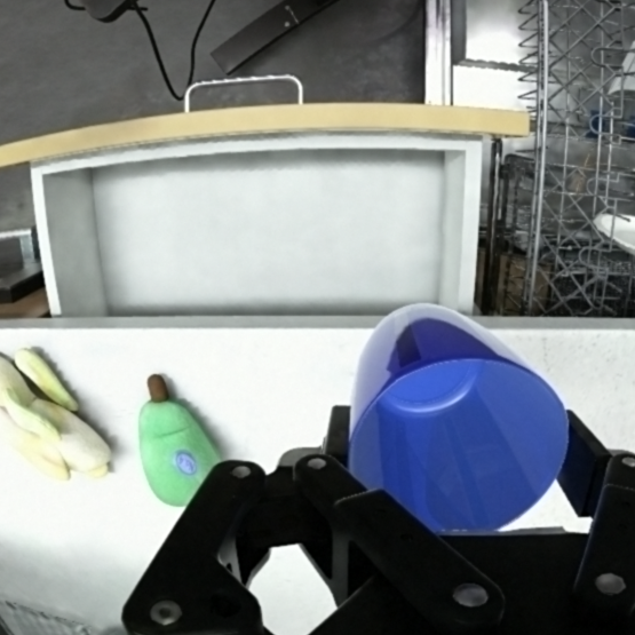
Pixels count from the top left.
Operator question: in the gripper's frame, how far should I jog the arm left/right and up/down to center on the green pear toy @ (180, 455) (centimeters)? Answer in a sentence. To center the green pear toy @ (180, 455) on the tool axis, the gripper moves 16.3cm to the left and 9.1cm down.
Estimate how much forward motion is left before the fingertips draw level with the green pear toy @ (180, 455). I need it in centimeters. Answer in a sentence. Only counting the approach direction, the green pear toy @ (180, 455) is forward of the fingertip plane by 12.4cm.
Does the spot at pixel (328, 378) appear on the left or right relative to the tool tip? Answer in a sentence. Relative to the end effector, the spot at pixel (328, 378) falls on the left.
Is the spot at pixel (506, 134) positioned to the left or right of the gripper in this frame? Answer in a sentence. In this image, the spot at pixel (506, 134) sits on the gripper's right.
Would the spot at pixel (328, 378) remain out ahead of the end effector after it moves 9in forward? No
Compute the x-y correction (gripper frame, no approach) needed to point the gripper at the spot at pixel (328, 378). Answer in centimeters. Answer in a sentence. Aligning the claw with the spot at pixel (328, 378) in the tool frame takes 5.9cm to the left and 4.6cm down.
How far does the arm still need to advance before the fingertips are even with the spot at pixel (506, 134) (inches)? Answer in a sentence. Along the gripper's pointing direction, the spot at pixel (506, 134) lies ahead of the fingertips by 7.6in.
